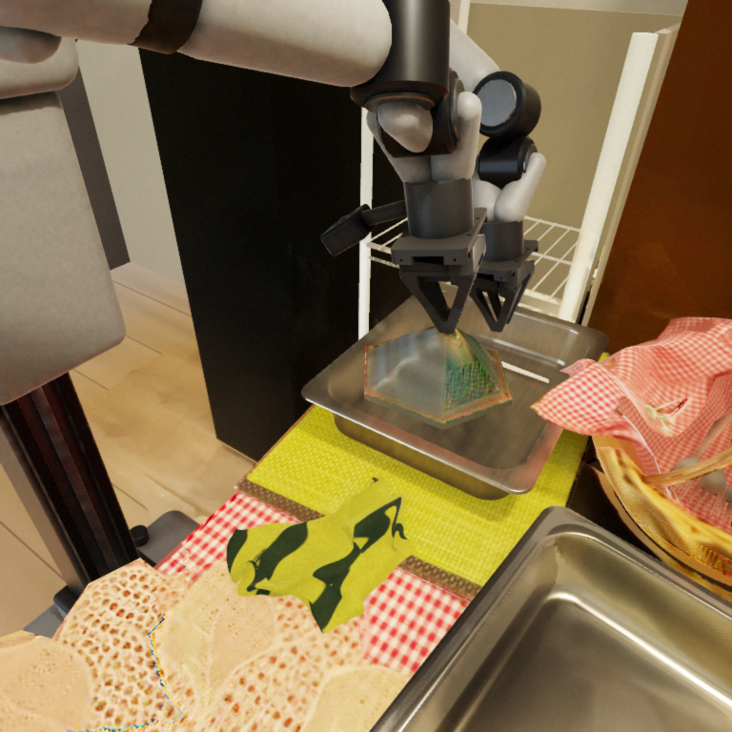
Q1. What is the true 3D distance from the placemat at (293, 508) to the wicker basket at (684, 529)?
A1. 13.9 inches

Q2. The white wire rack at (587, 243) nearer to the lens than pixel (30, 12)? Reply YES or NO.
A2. NO

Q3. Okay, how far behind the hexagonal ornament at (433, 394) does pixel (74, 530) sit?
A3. 12.5 inches

